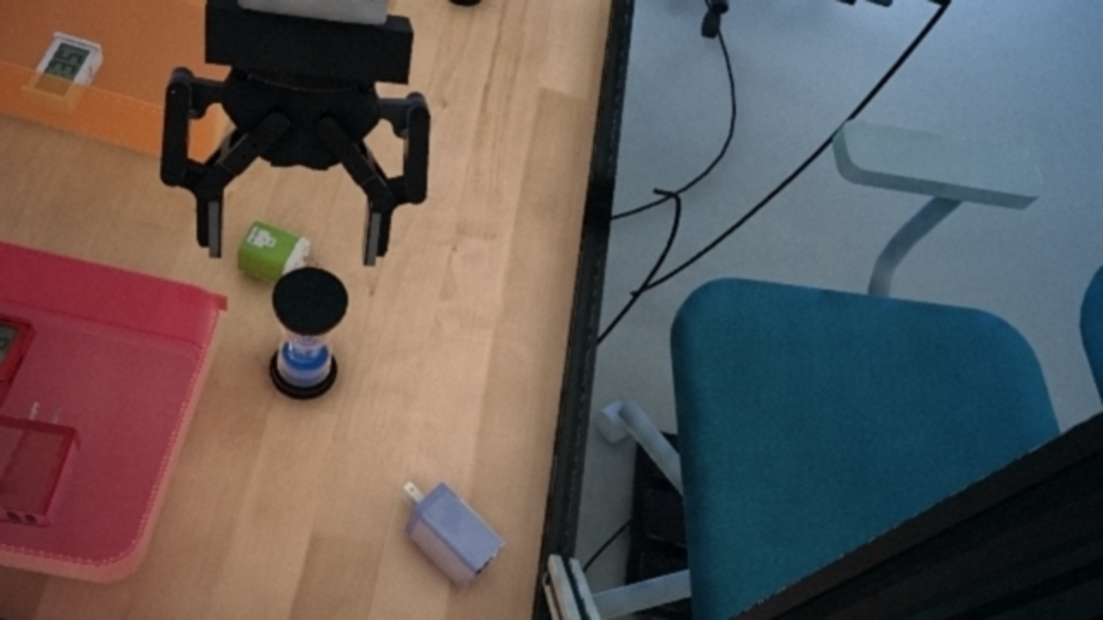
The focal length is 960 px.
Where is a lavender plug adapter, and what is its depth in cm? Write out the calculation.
Pixel: (455, 526)
Edge pixels: (404, 487), (484, 567)
Span in pixels = √((484 - 404)² + (567 - 487)²) = 113 px
Real span ≈ 7.4 cm
Distance from the camera = focal length · real span / span in pixels = 960 · 7.4 / 113 = 62.9 cm
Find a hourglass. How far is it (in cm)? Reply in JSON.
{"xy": [305, 374], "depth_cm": 64.1}
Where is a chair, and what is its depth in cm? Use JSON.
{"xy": [791, 427], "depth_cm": 104.9}
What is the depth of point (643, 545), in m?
1.47
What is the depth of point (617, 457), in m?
1.55
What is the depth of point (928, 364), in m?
1.14
